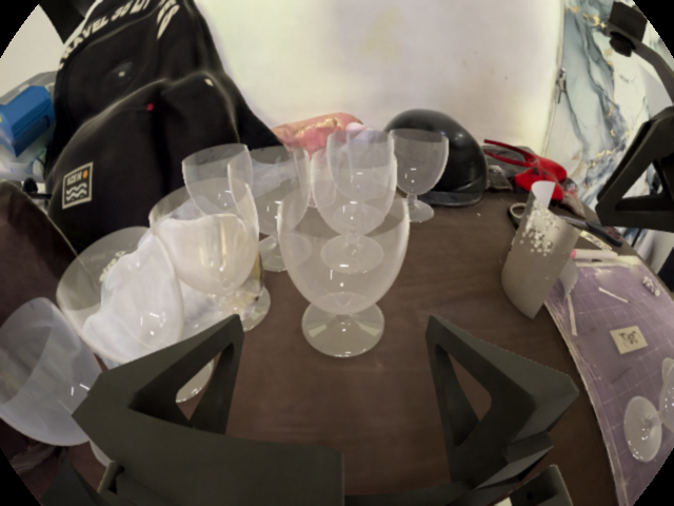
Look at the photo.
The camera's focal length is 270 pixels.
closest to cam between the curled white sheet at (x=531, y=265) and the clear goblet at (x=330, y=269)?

the clear goblet

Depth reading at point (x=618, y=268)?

about 241 mm

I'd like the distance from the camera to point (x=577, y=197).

about 387 mm

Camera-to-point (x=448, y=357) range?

about 108 mm

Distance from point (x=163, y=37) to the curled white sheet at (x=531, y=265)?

about 551 mm

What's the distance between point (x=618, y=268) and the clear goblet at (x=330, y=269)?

about 440 mm

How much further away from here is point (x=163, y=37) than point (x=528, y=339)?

about 69 mm

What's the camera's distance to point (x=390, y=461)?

about 124 mm

